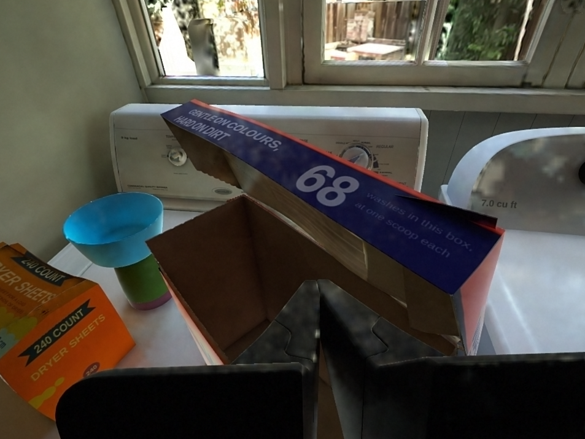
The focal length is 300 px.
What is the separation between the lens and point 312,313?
3.04 inches

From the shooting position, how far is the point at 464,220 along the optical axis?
10.3 centimetres

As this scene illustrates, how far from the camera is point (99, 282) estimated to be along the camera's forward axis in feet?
1.677

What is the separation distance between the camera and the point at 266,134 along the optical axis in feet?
0.537

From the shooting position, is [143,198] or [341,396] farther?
[143,198]

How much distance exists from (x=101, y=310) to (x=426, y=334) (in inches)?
13.69

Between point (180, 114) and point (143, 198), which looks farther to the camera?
point (143, 198)

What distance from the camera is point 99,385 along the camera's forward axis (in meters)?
0.034

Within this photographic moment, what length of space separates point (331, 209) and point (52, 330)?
0.338 meters

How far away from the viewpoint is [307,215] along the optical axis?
22.4 cm

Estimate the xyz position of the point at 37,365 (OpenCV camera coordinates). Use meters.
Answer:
(-0.254, 0.145, 0.303)

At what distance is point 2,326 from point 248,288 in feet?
0.829

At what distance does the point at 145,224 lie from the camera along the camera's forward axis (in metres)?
0.451

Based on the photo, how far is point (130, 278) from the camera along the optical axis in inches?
16.62

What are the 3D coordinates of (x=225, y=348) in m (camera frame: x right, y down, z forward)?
(-0.089, 0.172, 0.404)

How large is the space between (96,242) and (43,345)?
15.6 cm

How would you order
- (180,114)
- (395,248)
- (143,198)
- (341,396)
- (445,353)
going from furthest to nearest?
(143,198), (180,114), (445,353), (395,248), (341,396)
